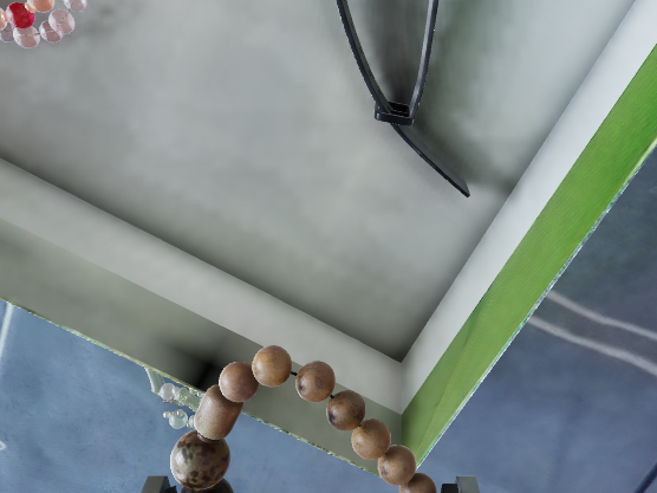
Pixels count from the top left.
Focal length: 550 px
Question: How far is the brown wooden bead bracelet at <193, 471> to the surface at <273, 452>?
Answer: 16.5 cm

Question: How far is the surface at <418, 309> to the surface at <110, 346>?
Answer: 11.7 cm

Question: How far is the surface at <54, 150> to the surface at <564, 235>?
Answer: 18.2 cm

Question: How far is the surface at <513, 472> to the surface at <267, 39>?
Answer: 20.8 cm

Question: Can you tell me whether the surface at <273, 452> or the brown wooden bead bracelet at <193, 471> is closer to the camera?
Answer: the brown wooden bead bracelet at <193, 471>

